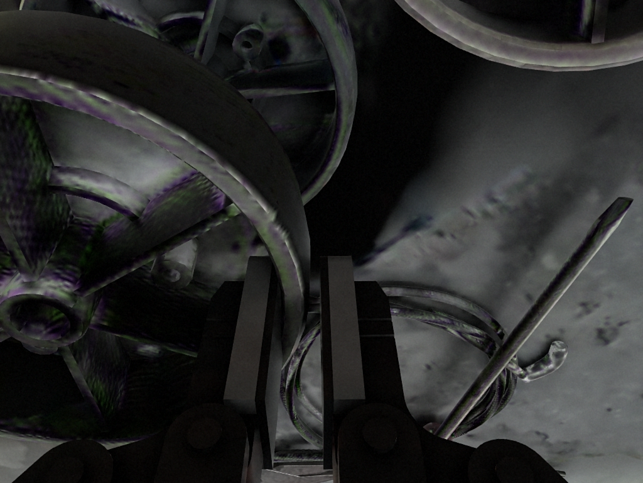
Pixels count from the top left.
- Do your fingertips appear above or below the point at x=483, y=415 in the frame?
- The fingertips appear above the point at x=483, y=415 in the frame.
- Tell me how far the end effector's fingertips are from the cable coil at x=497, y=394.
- 9 in away.
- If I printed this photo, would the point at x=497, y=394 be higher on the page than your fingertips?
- No.
